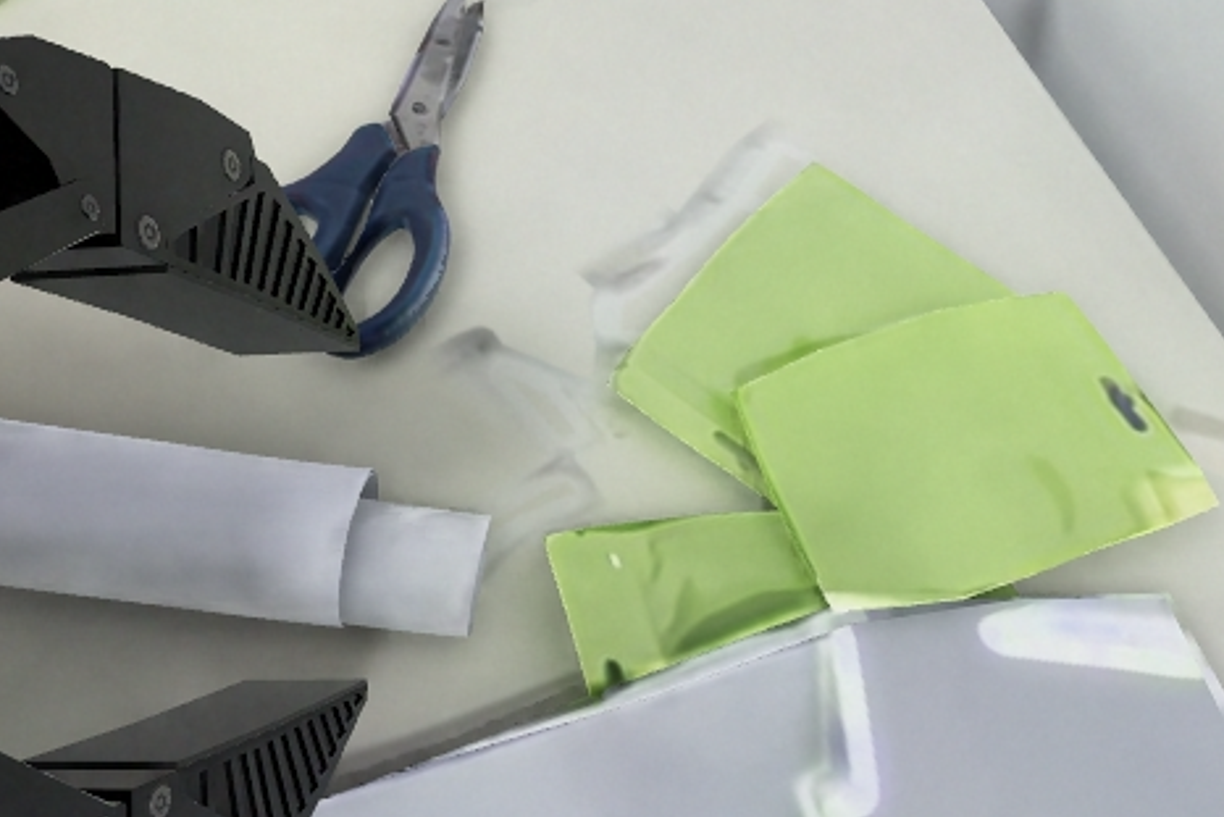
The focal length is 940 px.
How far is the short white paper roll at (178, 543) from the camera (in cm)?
27.3
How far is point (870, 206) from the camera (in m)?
0.406
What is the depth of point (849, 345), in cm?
35.6
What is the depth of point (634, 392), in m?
0.349
